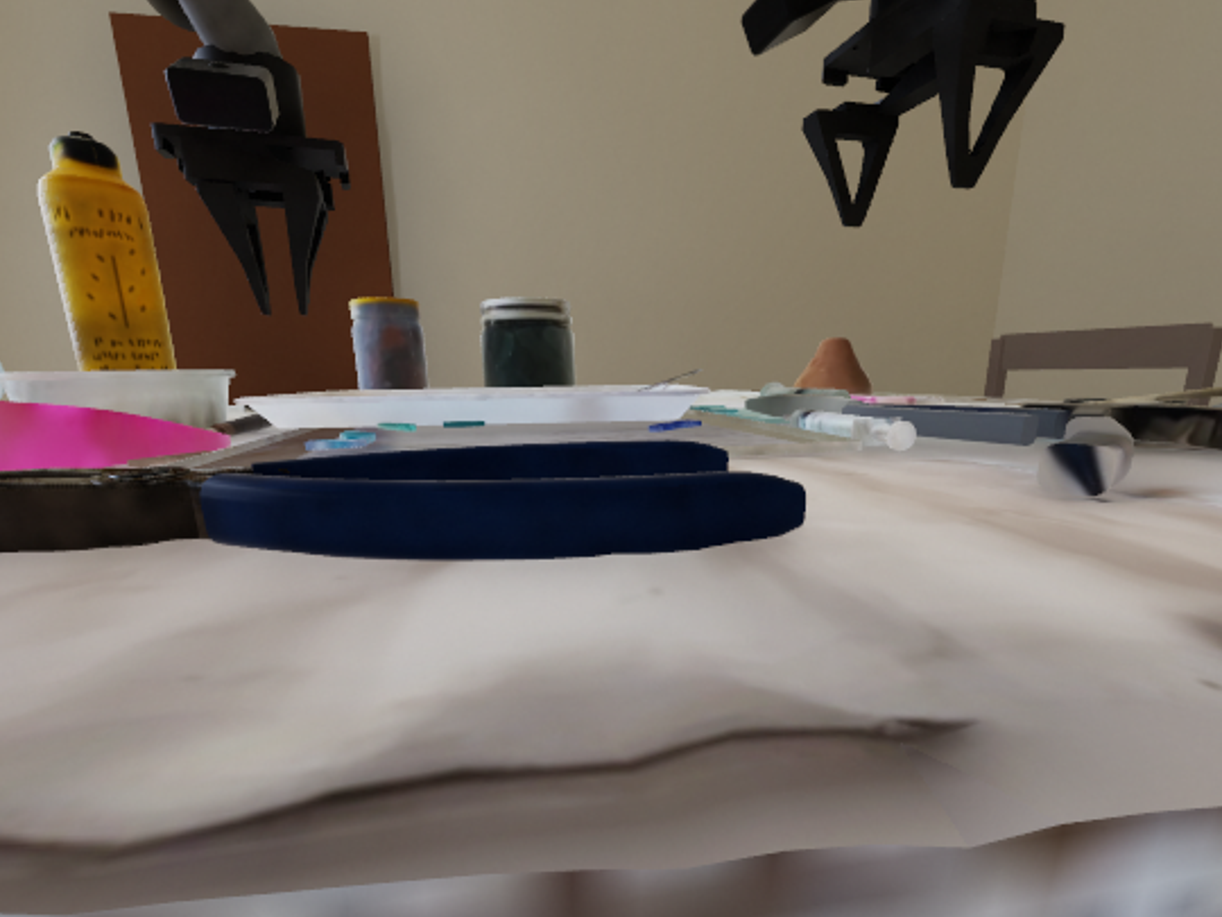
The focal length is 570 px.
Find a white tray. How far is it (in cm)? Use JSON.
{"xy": [369, 401], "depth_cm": 31.7}
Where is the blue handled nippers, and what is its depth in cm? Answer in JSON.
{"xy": [431, 492], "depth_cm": 10.4}
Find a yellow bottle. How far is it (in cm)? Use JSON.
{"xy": [116, 331], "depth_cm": 43.3}
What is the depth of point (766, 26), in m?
0.321
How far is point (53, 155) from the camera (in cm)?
41.3
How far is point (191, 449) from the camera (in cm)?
26.2
